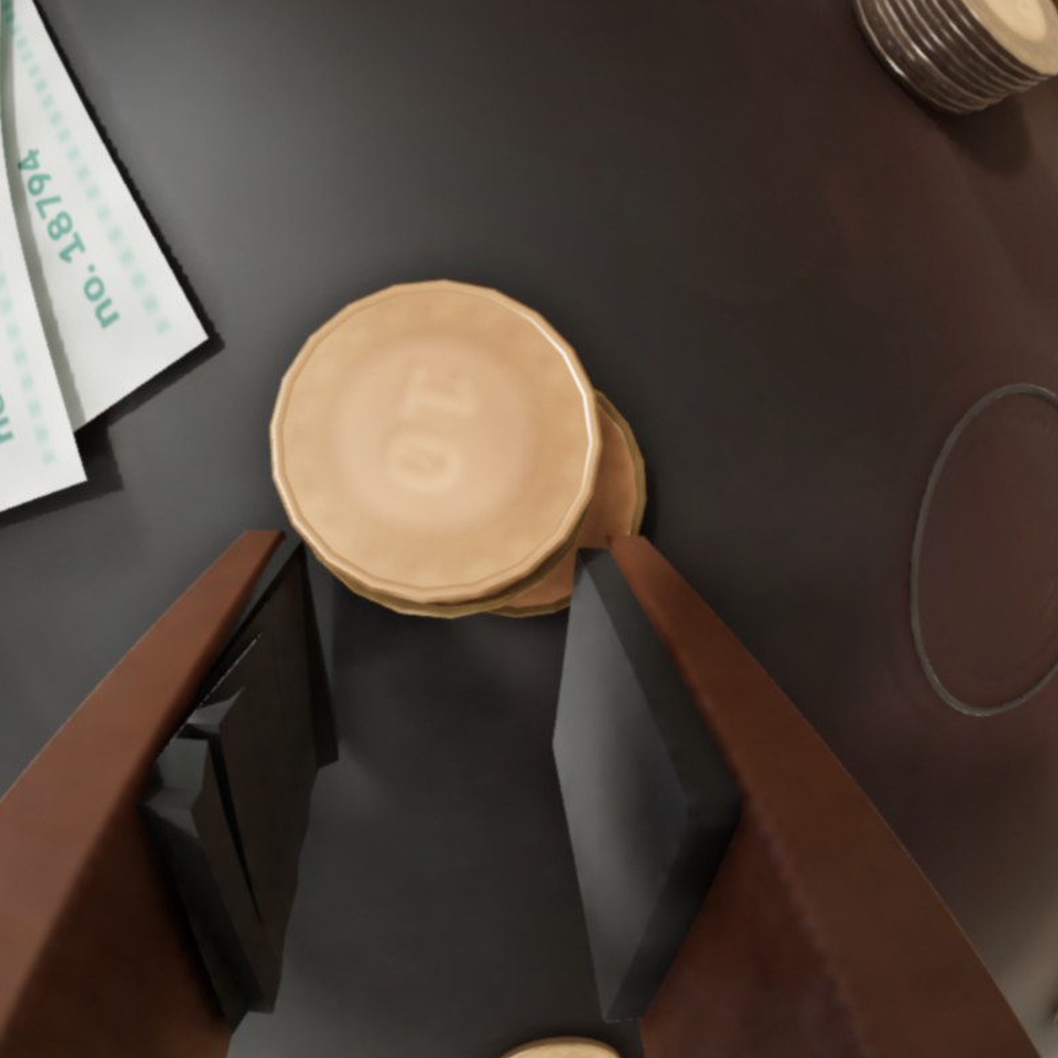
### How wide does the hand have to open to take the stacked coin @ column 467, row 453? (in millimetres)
Looks like 26mm.

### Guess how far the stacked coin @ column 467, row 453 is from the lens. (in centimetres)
Around 4.8cm.

